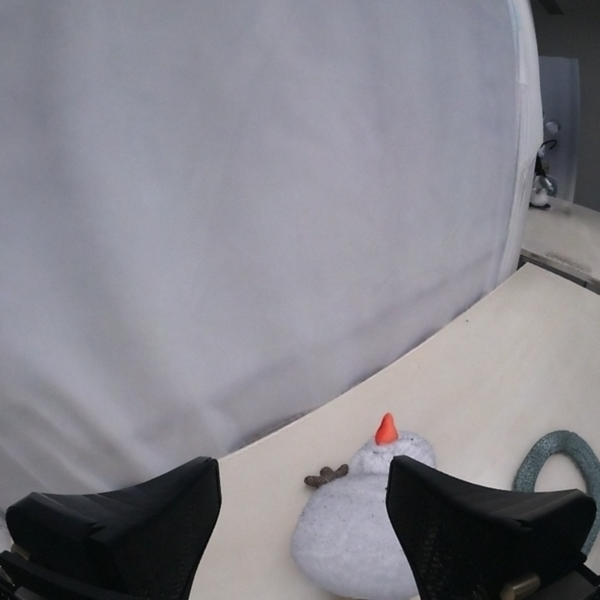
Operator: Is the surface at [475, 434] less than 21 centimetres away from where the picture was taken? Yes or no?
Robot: no
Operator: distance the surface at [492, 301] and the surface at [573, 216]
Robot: about 131.3 centimetres
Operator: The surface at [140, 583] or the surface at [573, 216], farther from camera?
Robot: the surface at [573, 216]
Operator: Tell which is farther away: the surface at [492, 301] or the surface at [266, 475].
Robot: the surface at [492, 301]
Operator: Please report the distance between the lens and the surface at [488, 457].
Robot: about 32.3 centimetres
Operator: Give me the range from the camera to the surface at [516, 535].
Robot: about 2.7 centimetres
